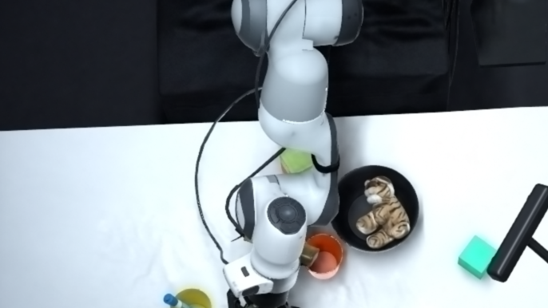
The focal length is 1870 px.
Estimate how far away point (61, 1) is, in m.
4.735
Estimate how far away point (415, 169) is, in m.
3.585
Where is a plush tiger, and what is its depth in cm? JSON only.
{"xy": [388, 209], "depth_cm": 348.3}
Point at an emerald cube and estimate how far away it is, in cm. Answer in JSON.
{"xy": [476, 254], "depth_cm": 347.9}
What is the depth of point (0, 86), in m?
4.664
